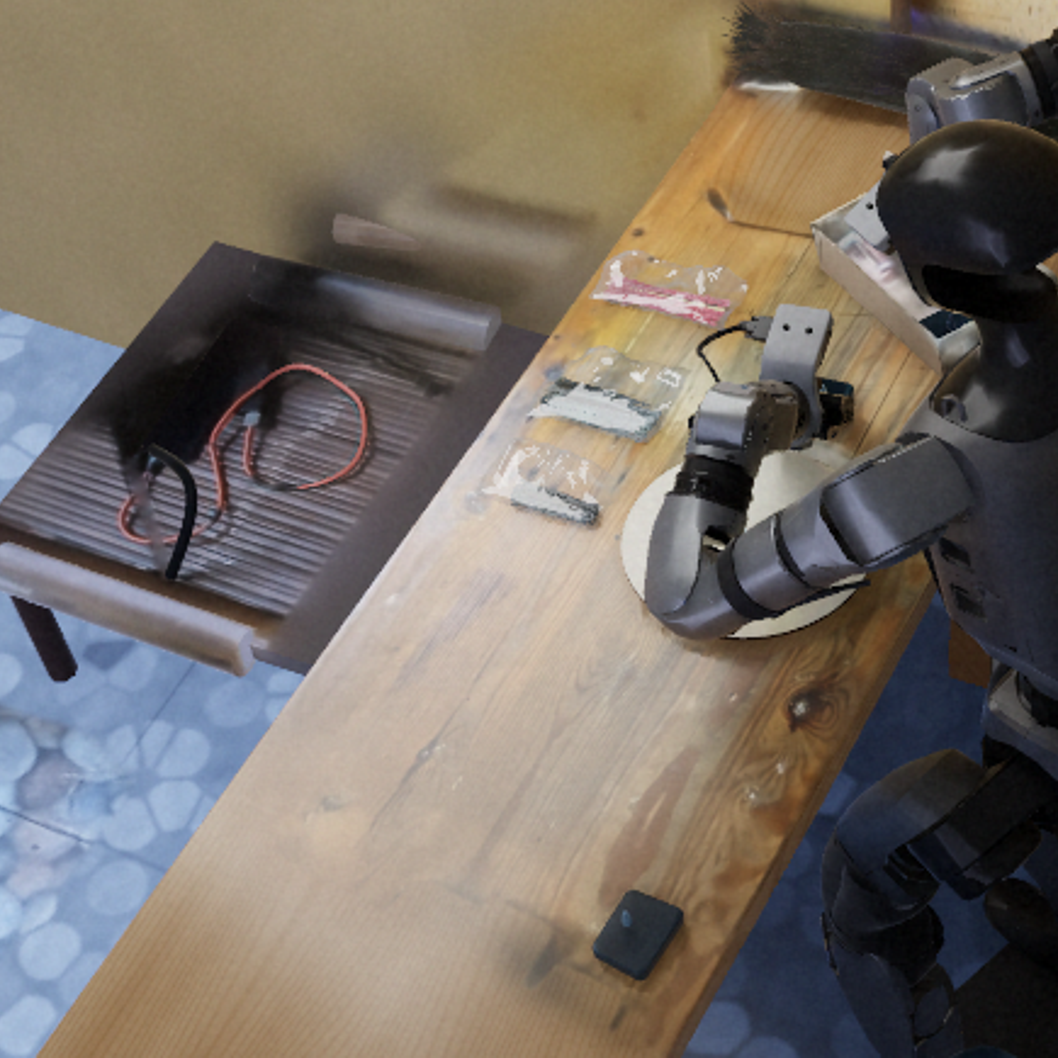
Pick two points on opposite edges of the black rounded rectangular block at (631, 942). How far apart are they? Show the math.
Physical size: about 6.4 cm
Edge pixels: (615, 969), (659, 900)
Size in pixels = sqrt((659 - 615)^2 + (969 - 900)^2) = 82 px
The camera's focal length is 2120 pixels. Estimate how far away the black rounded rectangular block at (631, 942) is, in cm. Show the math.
Depth = focal length * physical size / size in pixels = 2120 * 6.4 / 82 = 165.5 cm
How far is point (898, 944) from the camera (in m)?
2.005
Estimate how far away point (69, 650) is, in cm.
293.6
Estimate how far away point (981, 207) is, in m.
1.395
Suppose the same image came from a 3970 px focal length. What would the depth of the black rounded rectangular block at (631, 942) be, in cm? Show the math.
Depth = focal length * physical size / size in pixels = 3970 * 6.4 / 82 = 309.9 cm
